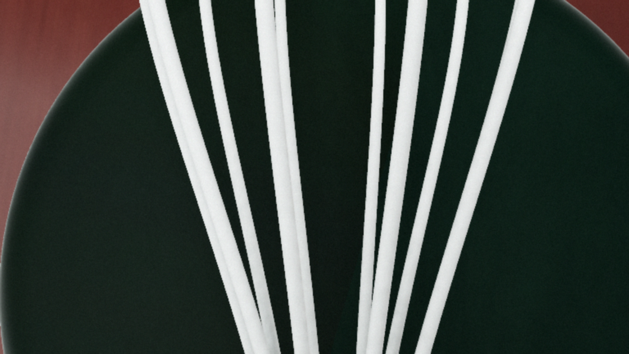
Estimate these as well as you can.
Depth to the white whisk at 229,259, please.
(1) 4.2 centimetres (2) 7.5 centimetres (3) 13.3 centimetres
2
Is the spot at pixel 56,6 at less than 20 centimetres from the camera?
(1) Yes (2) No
2
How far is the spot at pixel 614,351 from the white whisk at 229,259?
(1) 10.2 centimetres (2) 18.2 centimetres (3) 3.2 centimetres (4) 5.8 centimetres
1
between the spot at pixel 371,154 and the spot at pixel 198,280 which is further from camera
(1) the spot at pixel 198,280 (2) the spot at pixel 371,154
1
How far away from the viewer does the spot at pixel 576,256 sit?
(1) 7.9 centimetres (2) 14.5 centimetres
2
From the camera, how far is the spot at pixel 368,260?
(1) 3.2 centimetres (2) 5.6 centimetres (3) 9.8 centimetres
3
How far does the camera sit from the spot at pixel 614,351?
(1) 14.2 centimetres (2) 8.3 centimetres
1
